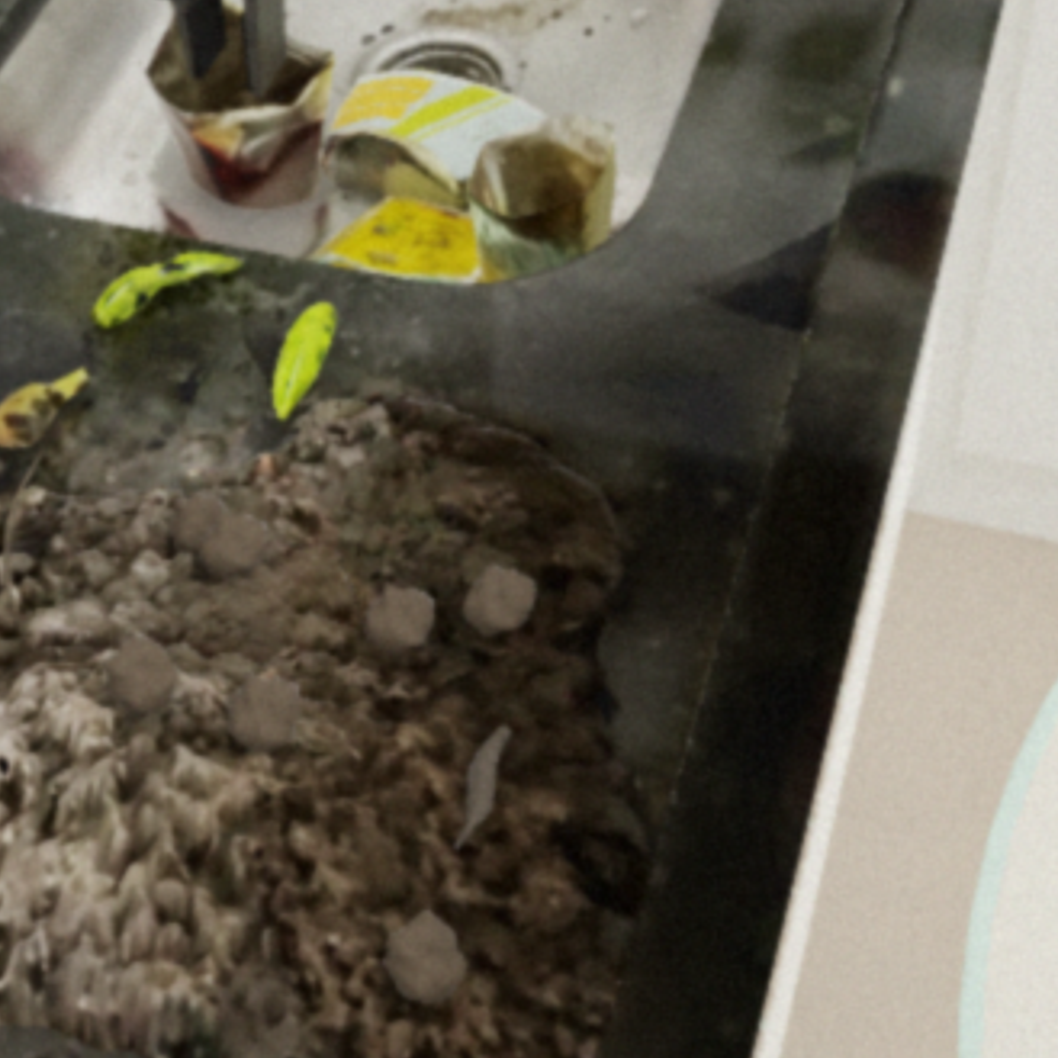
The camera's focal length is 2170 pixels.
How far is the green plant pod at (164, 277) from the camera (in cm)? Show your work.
True span ≈ 6.0 cm
Opposite edges: (90, 312), (217, 254)
Apparent span = sqrt((217 - 90)^2 + (312 - 254)^2) = 140 px
Distance = focal length * true span / apparent span = 2170 * 6.0 / 140 = 93.0 cm
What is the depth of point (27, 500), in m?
0.816
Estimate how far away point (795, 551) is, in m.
0.748
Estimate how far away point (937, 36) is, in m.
0.934
